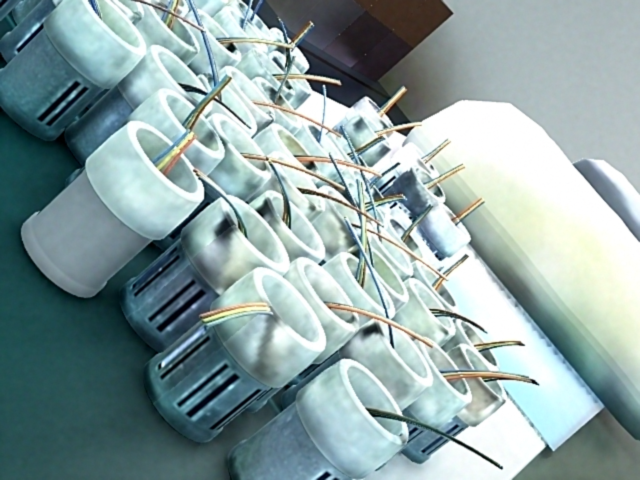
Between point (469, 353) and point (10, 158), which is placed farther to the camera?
point (469, 353)

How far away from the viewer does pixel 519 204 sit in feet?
3.320

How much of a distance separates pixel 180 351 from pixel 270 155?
139 millimetres

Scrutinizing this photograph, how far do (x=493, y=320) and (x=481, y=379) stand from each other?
412 mm

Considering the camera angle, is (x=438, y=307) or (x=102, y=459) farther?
(x=438, y=307)

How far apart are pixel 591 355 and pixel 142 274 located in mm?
735

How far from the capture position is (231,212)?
14.62 inches

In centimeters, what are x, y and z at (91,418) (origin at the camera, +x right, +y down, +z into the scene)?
(-6.7, 5.2, 30.4)

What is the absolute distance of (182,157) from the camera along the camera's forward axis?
353 millimetres

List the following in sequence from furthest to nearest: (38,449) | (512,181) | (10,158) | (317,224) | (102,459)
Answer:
1. (512,181)
2. (317,224)
3. (10,158)
4. (102,459)
5. (38,449)

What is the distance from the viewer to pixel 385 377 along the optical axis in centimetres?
39.6

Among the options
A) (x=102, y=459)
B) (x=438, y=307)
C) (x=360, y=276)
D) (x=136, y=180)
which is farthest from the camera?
(x=438, y=307)

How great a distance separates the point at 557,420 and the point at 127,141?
575 millimetres

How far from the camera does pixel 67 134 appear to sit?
422mm

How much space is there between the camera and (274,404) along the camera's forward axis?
0.414m

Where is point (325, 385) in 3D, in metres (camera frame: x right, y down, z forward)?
(0.002, 0.047, 0.335)

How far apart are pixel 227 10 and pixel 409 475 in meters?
0.280

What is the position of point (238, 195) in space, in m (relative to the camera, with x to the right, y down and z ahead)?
(-0.033, -0.018, 0.418)

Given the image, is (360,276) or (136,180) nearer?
(136,180)

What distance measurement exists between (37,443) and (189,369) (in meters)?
0.067

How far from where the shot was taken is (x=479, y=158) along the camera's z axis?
1012 mm

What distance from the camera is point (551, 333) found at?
103.0cm

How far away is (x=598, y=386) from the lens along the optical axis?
1.026 m
